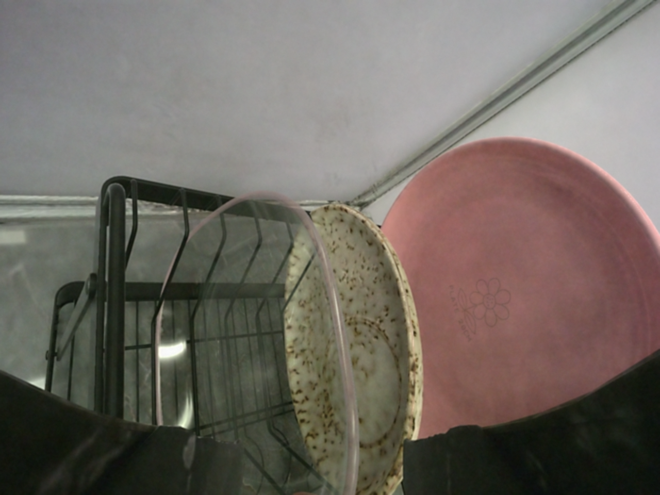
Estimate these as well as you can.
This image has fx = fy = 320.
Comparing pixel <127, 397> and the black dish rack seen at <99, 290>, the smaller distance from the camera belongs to the black dish rack seen at <99, 290>.
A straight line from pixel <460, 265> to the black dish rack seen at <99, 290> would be 21 cm long.
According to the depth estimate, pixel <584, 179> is 15 cm from the camera.
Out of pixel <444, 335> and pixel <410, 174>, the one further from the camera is pixel <410, 174>.
